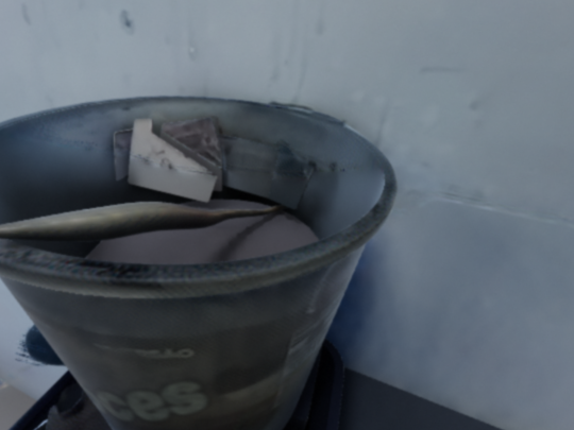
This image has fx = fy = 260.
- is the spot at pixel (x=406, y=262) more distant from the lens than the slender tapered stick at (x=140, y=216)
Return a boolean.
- true
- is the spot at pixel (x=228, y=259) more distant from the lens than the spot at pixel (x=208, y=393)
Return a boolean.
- true
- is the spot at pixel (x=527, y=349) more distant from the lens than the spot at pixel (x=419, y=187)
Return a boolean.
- true
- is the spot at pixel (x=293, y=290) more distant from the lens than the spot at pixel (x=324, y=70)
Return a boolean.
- false
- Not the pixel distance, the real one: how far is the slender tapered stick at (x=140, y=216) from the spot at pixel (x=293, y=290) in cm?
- 4.6 cm
